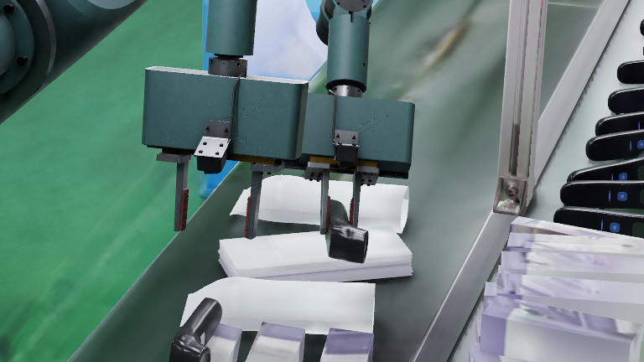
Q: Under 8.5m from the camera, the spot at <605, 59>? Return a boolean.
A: True
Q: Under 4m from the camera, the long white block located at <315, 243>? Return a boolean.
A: True
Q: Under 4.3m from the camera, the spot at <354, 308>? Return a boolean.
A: True
